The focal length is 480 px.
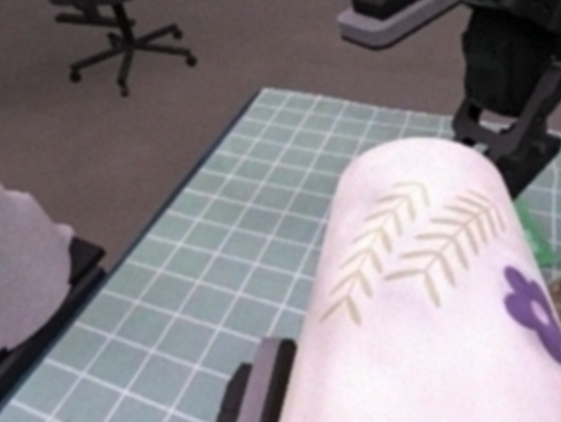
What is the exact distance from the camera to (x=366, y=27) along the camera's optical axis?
0.135 metres

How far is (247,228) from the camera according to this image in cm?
55.5

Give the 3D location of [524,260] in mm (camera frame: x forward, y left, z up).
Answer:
(105, -55, -10)

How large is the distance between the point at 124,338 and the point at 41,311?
0.289 feet

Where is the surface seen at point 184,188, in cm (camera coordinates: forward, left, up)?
(61.9, 11.6, 3.8)

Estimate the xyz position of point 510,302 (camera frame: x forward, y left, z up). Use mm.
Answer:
(92, -44, -16)

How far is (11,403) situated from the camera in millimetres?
461

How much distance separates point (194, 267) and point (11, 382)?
0.615ft

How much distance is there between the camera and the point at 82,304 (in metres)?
0.543

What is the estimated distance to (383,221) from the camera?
110 millimetres

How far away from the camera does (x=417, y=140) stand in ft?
0.419

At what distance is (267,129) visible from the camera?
2.223ft

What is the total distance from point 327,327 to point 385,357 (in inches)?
0.68

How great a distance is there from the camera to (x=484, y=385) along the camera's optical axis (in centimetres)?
7.9

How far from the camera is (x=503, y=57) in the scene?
0.171 m
